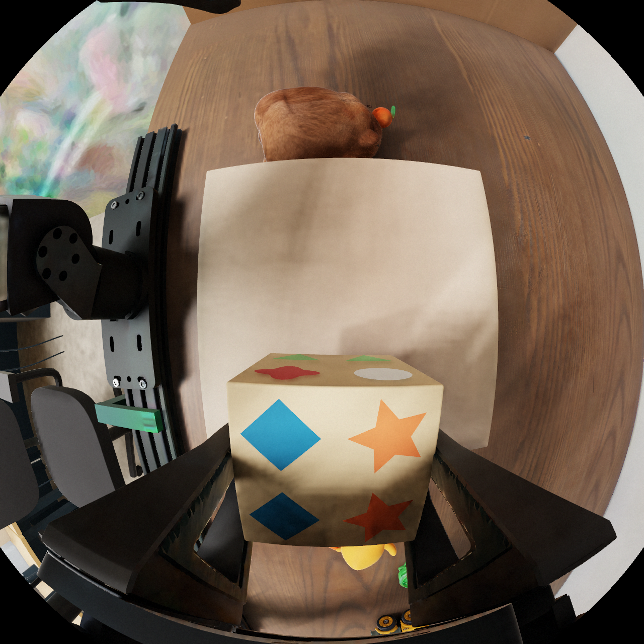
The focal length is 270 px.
**Range to the spot at pixel (x=239, y=64), in mm? Just the number.**
244

**Pick the nearer of the spot at pixel (x=598, y=284) and the brown plush capybara located at (x=295, y=123).**
brown plush capybara located at (x=295, y=123)

**How far back from the lens is the toy cube located at (x=321, y=425), in mm? Just the number.**
56

**Need the farther of the spot at pixel (x=350, y=244) and the spot at pixel (x=622, y=300) from the camera.**
spot at pixel (x=622, y=300)

